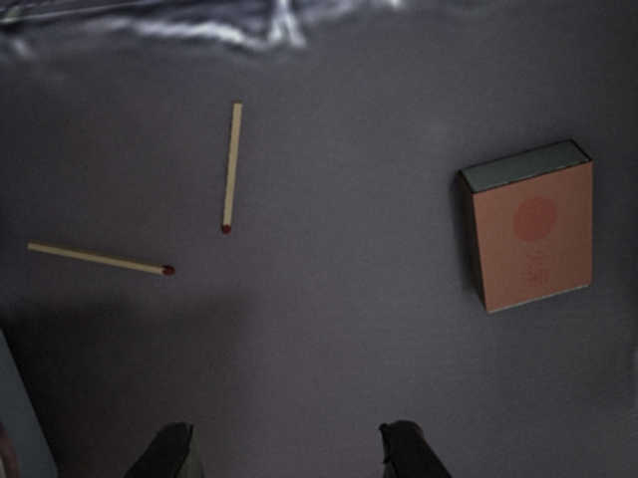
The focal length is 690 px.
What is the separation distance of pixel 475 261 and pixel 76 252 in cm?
12.1

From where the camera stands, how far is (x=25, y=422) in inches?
8.89

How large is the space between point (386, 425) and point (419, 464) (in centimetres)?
1.3

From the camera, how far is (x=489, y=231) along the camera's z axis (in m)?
0.203

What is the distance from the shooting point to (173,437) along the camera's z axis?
103 millimetres

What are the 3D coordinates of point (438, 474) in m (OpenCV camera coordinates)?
(0.016, 0.031, 0.092)

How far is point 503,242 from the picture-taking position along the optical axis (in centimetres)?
20.6

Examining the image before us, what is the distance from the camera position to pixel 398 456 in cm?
9.7

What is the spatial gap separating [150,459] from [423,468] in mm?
38

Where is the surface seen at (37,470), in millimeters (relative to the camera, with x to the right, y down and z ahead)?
(-95, 78, 232)

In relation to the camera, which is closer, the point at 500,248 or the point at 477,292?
the point at 500,248

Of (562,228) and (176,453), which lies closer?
(176,453)

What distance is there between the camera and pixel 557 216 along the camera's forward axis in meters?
0.204

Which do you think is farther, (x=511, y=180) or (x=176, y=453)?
(x=511, y=180)

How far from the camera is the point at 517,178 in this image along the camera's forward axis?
0.195 metres

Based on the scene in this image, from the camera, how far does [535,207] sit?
20.0 centimetres

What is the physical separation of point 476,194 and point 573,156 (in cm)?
3.1
